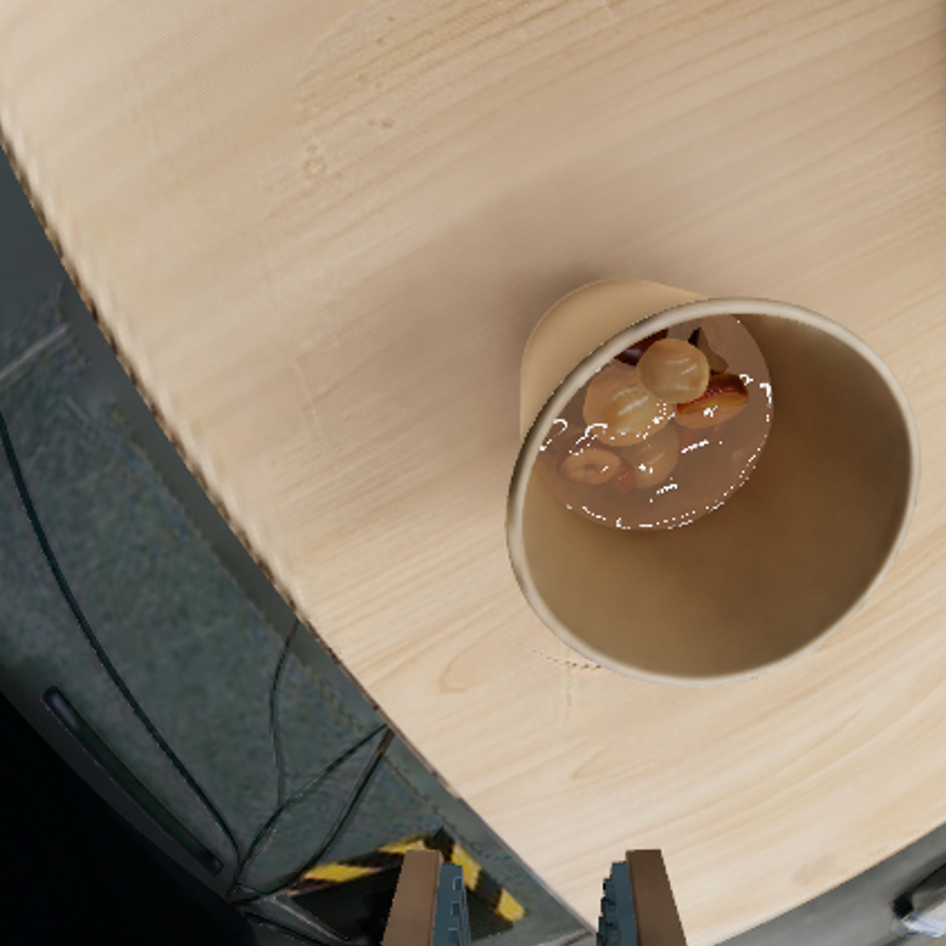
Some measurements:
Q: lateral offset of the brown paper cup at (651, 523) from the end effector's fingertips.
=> 2.8 cm to the right or so.
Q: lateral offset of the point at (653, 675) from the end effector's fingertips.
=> 2.1 cm to the right or so.
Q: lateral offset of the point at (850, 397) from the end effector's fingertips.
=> 5.9 cm to the right or so.
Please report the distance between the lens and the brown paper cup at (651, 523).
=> Approximately 16.9 cm.
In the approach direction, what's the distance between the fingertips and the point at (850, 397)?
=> The point at (850, 397) is 6.1 cm ahead.
